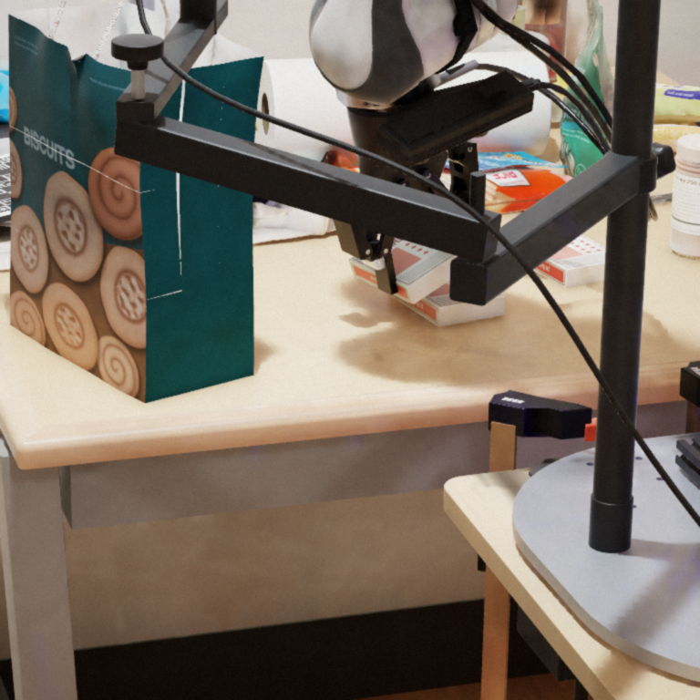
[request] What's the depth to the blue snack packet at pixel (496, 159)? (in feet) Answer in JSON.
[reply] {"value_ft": 8.7}
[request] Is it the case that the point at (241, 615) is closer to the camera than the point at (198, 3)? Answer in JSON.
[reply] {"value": false}
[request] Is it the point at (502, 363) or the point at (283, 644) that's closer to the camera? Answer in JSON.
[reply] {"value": "point at (502, 363)"}
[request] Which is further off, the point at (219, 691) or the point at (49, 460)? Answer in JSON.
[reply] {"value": "point at (219, 691)"}
